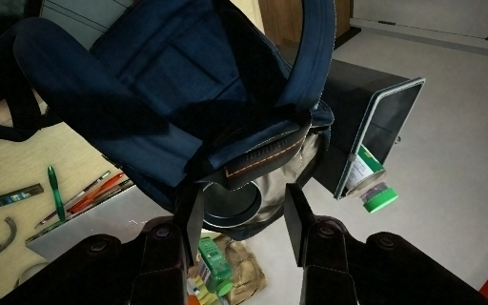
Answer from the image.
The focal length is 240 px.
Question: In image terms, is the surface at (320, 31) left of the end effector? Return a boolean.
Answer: false

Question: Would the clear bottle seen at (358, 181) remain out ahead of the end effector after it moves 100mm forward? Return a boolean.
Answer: true

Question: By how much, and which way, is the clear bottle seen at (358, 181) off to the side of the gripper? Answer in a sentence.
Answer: Taken left-right from the claw, the clear bottle seen at (358, 181) is located 201mm right.

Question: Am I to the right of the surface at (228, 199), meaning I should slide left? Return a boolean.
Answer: true

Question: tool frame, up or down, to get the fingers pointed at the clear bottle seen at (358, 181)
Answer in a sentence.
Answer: In the end effector's frame, the vertical direction toward the clear bottle seen at (358, 181) is down.

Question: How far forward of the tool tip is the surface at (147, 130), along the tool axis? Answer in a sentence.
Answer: Looking down the gripper's axis, the fingertips are behind the surface at (147, 130) by 111mm.

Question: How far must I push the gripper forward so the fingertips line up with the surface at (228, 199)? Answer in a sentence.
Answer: The remaining forward travel before the fingers are even with the surface at (228, 199) is 184mm.

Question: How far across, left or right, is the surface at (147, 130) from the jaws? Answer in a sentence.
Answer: To line the gripper up with the surface at (147, 130), it needs to move 94mm left.

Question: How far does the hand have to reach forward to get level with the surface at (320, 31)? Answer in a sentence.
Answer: The remaining forward travel before the fingers are even with the surface at (320, 31) is 179mm.

